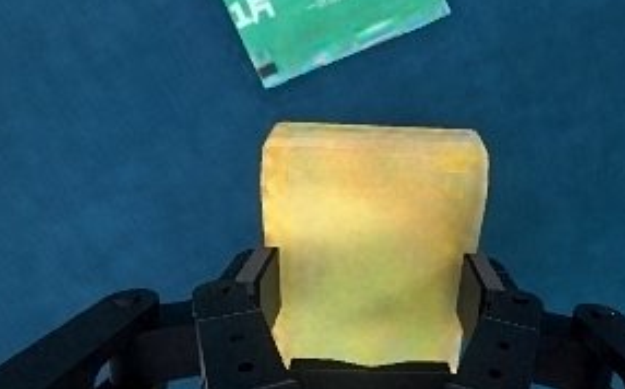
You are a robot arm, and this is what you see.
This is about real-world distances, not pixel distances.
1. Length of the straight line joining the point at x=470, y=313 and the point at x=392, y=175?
0.047 m
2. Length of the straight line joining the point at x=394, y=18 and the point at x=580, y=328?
0.152 m
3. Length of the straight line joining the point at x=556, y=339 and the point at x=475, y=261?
0.037 m
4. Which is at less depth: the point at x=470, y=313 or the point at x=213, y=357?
the point at x=213, y=357
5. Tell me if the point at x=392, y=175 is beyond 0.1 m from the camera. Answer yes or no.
yes
